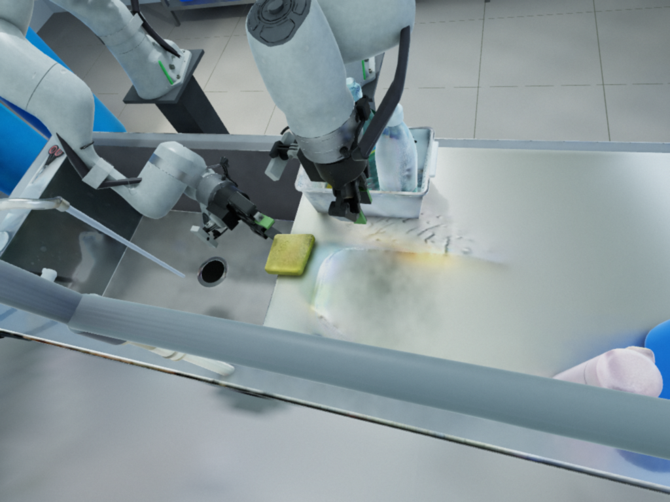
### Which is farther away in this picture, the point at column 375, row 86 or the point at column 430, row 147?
point at column 375, row 86

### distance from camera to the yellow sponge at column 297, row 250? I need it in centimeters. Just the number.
76.9

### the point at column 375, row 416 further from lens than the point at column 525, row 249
No

